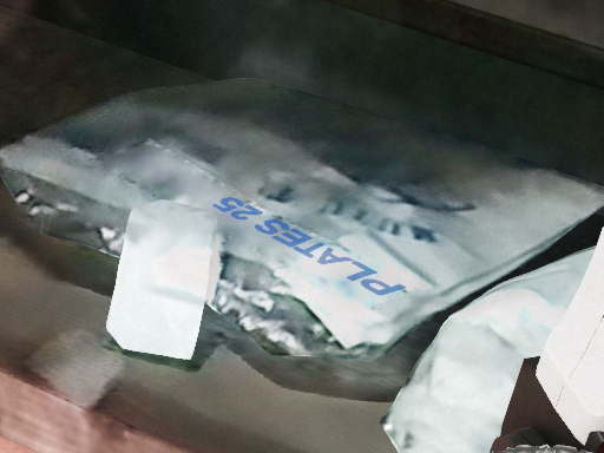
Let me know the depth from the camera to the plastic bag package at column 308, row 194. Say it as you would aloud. One hundred sixty centimetres.
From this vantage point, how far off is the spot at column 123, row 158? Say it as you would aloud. One hundred sixty-three centimetres.
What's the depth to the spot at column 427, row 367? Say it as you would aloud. One hundred forty-one centimetres.
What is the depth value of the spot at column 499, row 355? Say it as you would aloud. One hundred thirty-eight centimetres.
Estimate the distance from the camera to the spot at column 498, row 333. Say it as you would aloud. One hundred thirty-nine centimetres.
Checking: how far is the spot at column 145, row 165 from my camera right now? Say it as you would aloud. One hundred sixty-one centimetres.
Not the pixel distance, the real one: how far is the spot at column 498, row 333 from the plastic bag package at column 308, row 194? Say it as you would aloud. Twenty-five centimetres.
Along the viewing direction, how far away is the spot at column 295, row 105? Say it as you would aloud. One hundred seventy-seven centimetres.
